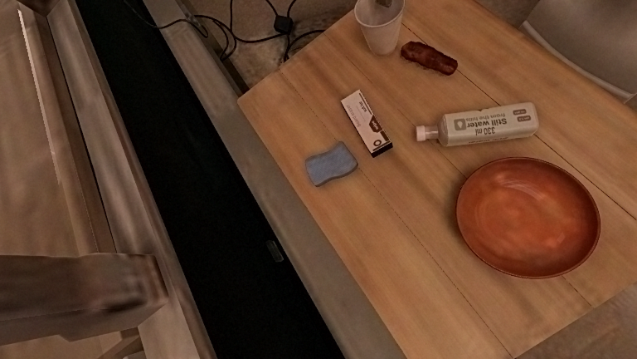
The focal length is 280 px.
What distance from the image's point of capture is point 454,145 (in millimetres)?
578

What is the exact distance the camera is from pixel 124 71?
645 millimetres

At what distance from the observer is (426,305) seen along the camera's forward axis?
530mm

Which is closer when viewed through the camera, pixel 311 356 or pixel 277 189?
pixel 311 356

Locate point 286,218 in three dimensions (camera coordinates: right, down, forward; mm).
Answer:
(-81, 100, 725)

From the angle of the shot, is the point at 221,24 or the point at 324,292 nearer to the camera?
the point at 324,292

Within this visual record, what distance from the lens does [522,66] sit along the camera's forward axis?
0.597 metres

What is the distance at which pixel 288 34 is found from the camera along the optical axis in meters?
1.397

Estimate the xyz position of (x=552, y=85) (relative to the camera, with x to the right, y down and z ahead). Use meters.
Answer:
(0.469, -0.188, 0.570)

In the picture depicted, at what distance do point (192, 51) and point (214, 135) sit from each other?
361 mm

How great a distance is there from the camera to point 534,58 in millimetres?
594

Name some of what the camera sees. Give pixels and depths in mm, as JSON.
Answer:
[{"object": "reddish brown bumpy bar", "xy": [430, 56], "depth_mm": 628}, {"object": "blue grey sponge", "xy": [326, 168], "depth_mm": 641}, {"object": "white bottle", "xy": [447, 131], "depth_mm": 554}]

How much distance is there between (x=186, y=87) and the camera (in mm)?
973

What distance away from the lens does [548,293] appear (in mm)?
483

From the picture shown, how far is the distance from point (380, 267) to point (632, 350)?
78.8cm

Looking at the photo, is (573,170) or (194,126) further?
(194,126)

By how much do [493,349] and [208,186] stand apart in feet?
2.051

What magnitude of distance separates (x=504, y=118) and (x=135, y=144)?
0.664m
